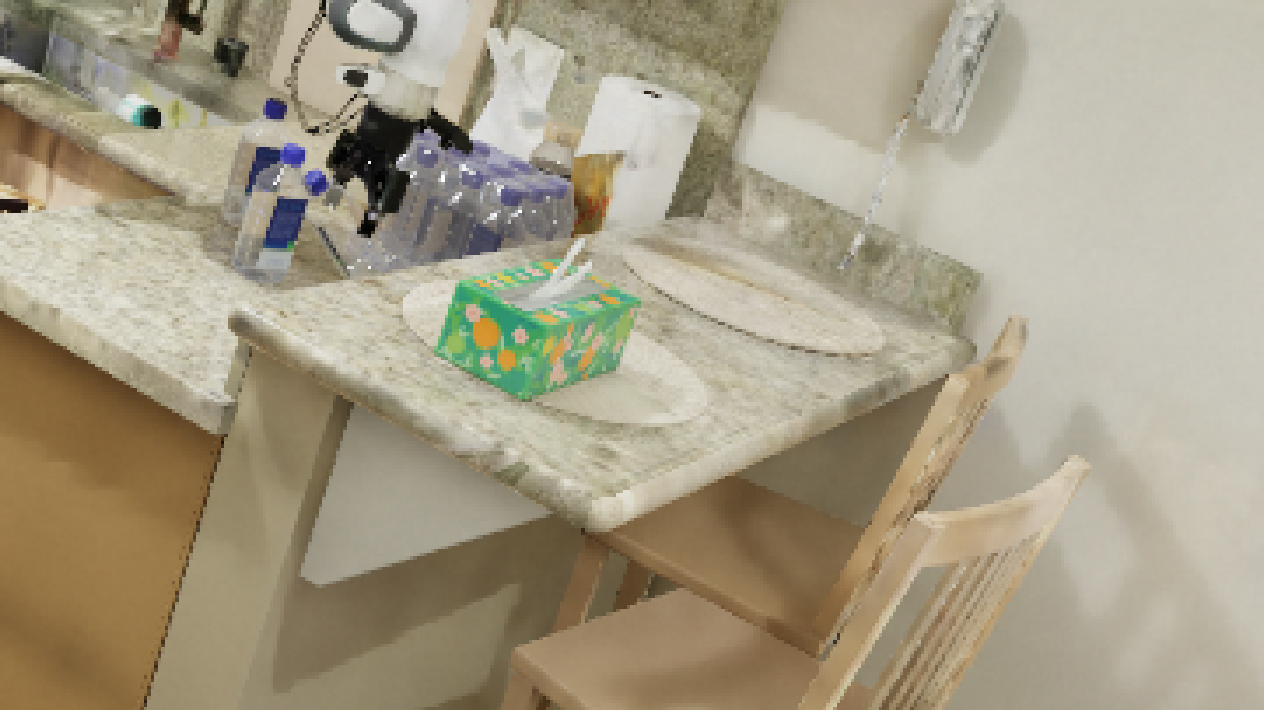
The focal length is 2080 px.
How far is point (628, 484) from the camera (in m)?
2.155
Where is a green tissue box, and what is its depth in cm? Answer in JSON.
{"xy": [582, 344], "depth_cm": 233.0}
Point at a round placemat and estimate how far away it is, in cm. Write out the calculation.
Pixel: (775, 309)
Edge pixels: (623, 247), (885, 346)
Size in the image = sqrt((885 - 623)^2 + (346 - 247)^2) = 280 px
Actual size ≈ 39.6 cm
Distance = focal length * actual size / size in the image = 2080 * 39.6 / 280 = 294.2 cm
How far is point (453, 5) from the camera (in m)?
2.659
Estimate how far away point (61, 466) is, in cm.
245.8
